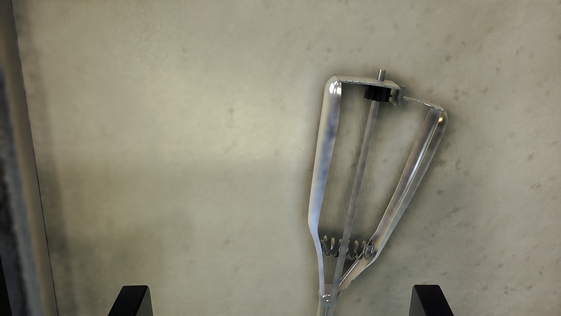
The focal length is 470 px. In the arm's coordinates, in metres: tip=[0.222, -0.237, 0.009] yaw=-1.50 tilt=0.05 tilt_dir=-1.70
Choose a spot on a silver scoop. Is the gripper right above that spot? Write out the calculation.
Silver scoop: pixel (332, 95)
Spot straight below the gripper: (271, 152)
Gap right in the picture ≈ 0.027 m
Gap up in the picture ≈ 0.034 m
Picture right, in the arm's axes = (cos(yaw), sin(yaw)) = (cos(-1.50), sin(-1.50)) = (0.071, -0.997)
Picture up, in the arm's axes = (-sin(yaw), cos(yaw)) = (0.997, 0.071)
Move = gap right × picture right + gap up × picture up = 0.027 × (0.071, -0.997) + 0.034 × (0.997, 0.071) = (0.036, -0.025) m
Target = tip + move = (0.222, -0.237) + (0.036, -0.025) = (0.258, -0.262) m
Length of the move = √(0.036² + (-0.025)²) = 0.044 m
Lined up (within 0.02 m)? 0.044 ≥ 0.02, so no
